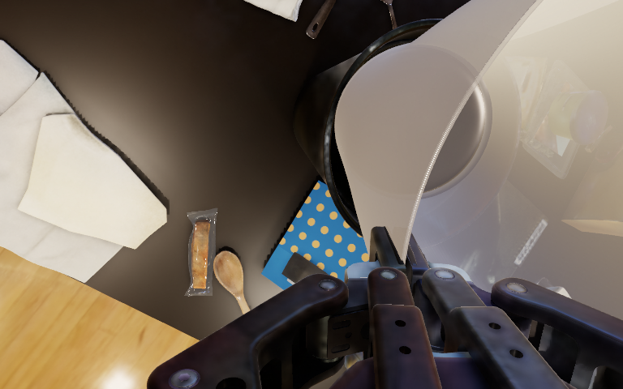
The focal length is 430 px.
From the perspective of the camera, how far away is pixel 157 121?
652 mm

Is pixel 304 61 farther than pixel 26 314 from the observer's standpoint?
No

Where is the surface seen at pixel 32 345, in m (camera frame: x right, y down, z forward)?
(-0.916, 0.496, 1.405)

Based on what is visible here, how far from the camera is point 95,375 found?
1512mm

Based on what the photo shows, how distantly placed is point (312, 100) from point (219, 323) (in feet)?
1.476

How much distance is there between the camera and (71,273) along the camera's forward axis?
0.633m

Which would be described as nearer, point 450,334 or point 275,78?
point 450,334

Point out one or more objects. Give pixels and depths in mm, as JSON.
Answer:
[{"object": "snack packet", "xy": [207, 235], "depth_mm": 706}, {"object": "wooden spoon", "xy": [224, 263], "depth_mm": 750}, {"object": "metal utensil", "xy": [321, 18], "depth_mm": 698}]

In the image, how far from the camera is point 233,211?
2.413 feet

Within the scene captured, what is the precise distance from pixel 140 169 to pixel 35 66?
0.193 m

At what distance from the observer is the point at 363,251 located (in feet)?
2.315

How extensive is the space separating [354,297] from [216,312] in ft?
2.308

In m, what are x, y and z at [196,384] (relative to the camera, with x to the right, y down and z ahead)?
(-0.022, 0.037, 0.083)

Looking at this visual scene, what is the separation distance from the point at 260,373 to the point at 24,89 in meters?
0.620

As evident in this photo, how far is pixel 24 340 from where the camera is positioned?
139.2 centimetres

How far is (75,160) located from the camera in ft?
1.969

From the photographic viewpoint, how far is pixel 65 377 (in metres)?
1.474

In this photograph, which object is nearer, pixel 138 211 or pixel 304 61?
pixel 138 211
